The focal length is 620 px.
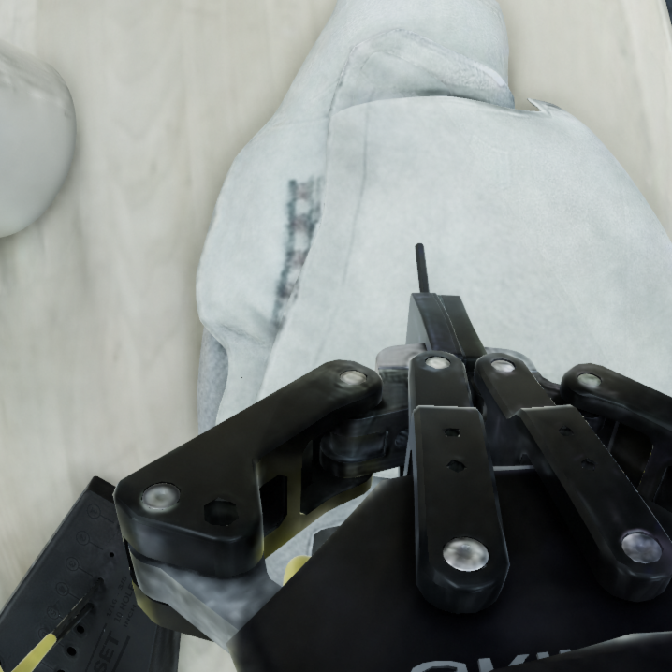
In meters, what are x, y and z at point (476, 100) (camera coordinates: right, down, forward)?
(0.054, -0.088, 0.218)

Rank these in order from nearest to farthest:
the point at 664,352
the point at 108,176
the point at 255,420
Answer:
the point at 255,420, the point at 664,352, the point at 108,176

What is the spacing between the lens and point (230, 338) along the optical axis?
24.3 centimetres

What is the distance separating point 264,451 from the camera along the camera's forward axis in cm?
10.0

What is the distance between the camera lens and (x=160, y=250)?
277 millimetres

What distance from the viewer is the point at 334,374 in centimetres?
12.1

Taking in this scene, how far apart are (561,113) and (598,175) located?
0.037 meters

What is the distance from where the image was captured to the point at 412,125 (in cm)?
21.5

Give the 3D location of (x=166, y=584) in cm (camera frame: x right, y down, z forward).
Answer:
(-2.5, 3.8, 8.7)

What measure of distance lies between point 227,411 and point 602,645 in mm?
201

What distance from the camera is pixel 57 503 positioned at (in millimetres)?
298

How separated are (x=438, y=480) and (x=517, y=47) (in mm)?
230

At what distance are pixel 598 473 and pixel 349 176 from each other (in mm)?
166

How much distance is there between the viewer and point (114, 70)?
271 mm

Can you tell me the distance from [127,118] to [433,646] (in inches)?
10.72

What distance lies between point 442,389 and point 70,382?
0.757ft

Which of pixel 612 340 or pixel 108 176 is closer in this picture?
pixel 612 340

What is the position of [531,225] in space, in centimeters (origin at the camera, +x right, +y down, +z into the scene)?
(7.0, -3.9, 21.3)

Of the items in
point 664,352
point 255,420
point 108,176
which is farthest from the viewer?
point 108,176

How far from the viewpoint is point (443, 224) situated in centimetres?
22.0

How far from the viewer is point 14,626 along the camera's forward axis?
276mm

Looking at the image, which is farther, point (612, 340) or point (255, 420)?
point (612, 340)
